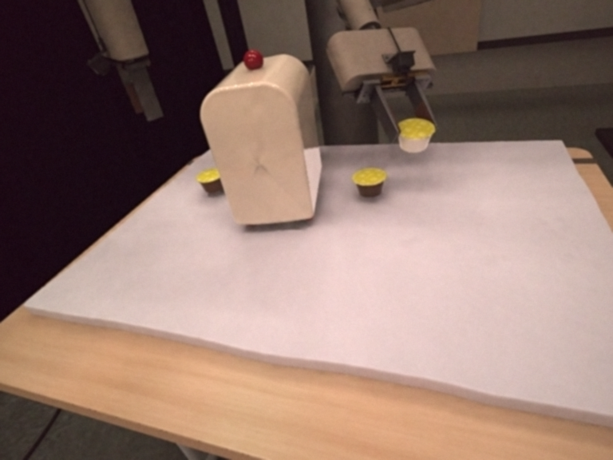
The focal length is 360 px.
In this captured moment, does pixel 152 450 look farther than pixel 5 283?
No

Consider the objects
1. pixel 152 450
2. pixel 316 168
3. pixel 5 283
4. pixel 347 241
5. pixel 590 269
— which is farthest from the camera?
pixel 5 283

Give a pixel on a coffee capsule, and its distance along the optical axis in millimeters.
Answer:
(370, 184), 537 millimeters

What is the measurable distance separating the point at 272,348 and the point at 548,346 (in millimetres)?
256

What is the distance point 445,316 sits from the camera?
0.370m

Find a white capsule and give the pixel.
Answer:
(417, 129)

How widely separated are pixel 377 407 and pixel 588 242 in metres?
0.314

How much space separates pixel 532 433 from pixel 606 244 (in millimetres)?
249

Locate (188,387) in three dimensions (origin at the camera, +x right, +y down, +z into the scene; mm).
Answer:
(-121, 162, 374)

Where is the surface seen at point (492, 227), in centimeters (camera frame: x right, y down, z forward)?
(24.0, -0.4, 47.0)

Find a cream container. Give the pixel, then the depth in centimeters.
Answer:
(258, 180), 48.7 centimeters

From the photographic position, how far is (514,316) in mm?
357

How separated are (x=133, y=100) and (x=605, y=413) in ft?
2.438

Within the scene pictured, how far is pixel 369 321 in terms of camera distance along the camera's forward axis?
38.0 centimetres

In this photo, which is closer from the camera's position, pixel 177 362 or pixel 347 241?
pixel 177 362

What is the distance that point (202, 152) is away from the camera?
2.204 m

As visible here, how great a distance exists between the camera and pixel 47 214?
136.2 centimetres

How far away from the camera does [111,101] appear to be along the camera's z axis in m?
1.545

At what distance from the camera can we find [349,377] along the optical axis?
355 millimetres

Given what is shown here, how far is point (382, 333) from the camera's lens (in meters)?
0.365
